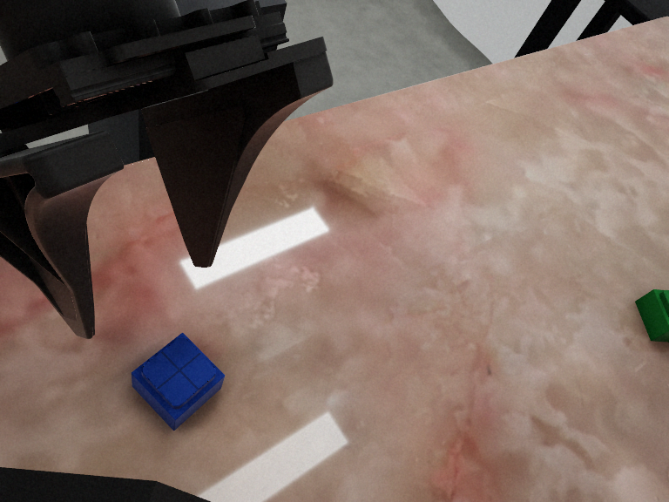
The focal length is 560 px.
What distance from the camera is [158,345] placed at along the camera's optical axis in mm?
297

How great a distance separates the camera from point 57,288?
0.213 metres

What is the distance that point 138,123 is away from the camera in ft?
1.671

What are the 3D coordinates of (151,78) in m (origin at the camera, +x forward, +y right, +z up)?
(0.153, -0.051, 0.048)

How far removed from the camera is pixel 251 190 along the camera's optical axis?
0.370 m

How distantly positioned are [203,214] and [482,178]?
0.261m

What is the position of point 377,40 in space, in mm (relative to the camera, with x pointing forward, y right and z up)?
(1780, 138, 674)

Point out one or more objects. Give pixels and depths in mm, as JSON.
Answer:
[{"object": "blue toy brick", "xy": [175, 398], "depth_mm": 261}]

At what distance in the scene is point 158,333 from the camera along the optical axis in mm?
300

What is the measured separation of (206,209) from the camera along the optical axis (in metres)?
0.248

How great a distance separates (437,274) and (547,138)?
203mm

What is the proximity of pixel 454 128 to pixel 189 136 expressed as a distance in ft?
0.935

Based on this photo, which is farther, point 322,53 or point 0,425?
point 0,425

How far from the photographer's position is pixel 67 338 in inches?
11.25

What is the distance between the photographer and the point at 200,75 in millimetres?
158

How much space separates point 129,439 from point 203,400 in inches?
1.51

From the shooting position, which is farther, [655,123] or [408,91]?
[655,123]

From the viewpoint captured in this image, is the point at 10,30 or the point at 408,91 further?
the point at 408,91
